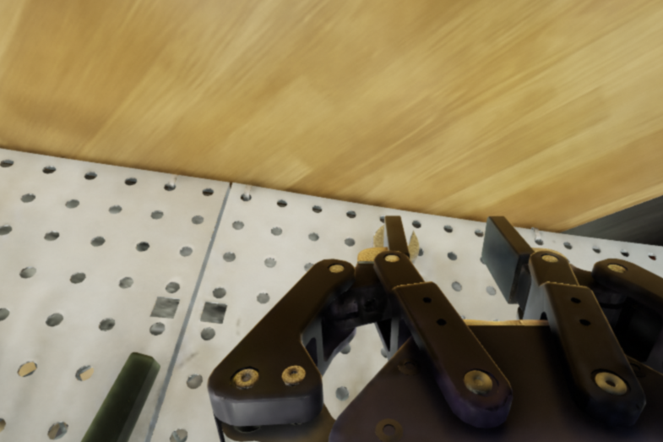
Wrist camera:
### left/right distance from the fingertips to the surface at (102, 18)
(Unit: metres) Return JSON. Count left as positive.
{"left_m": 0.167}

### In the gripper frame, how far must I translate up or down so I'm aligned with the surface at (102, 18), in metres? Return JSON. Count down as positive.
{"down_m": -0.089}

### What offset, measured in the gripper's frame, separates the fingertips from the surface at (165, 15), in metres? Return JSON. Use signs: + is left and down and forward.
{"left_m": 0.135, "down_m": -0.090, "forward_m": 0.062}

